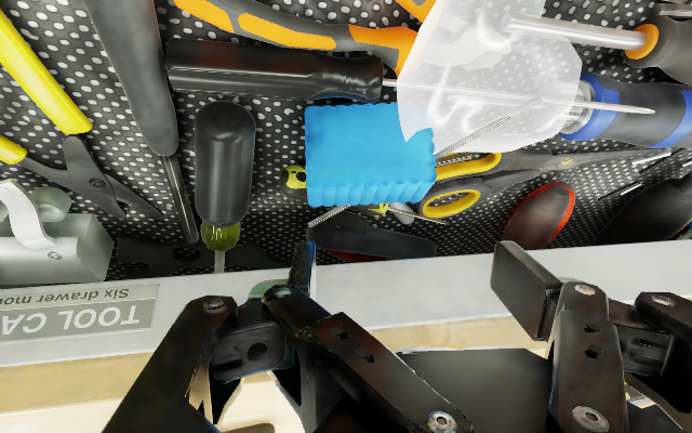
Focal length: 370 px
the black orange screwdriver at pixel (663, 34) camera distance: 0.171 m
depth reading for the blue block at pixel (376, 153): 0.181 m
camera range to the black fluted screwdriver at pixel (270, 66): 0.158 m
distance from camera to the clear plastic bag at pixel (475, 81): 0.174 m
the black fluted screwdriver at pixel (270, 66) to the blue block at pixel (376, 153) straight line: 0.061 m
the surface at (611, 417) to the clear plastic bag at pixel (475, 81) dist: 0.147 m
how much farther the surface at (457, 343) is than the surface at (410, 406): 0.125 m
